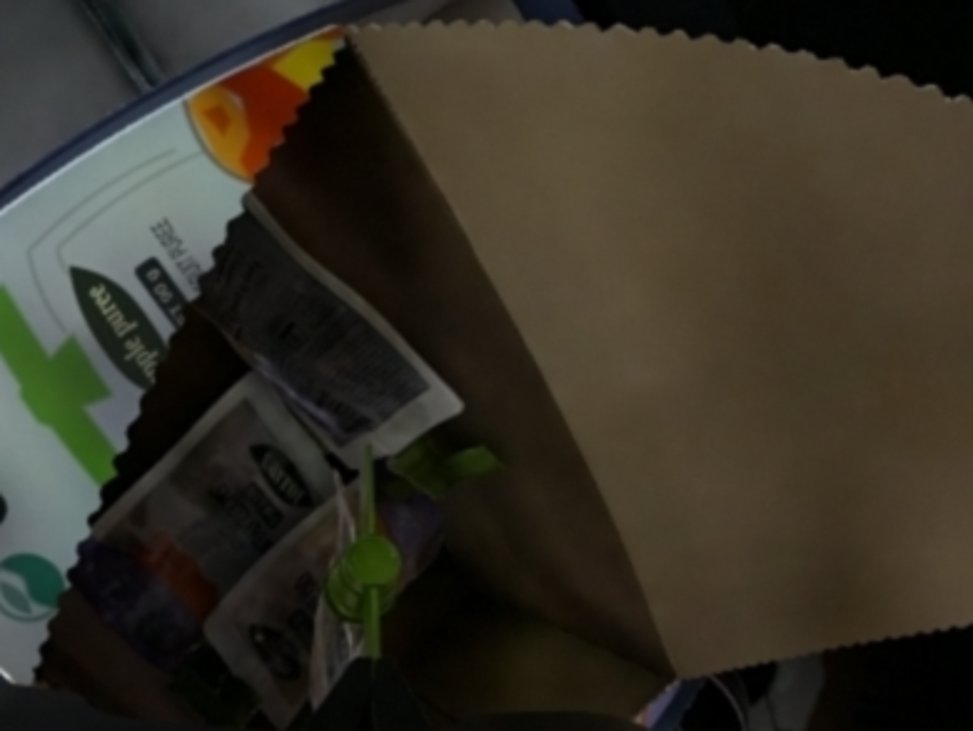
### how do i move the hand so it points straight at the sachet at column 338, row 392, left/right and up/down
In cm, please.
left: 1.5, up: 3.0

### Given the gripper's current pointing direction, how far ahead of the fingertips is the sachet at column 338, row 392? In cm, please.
9.9

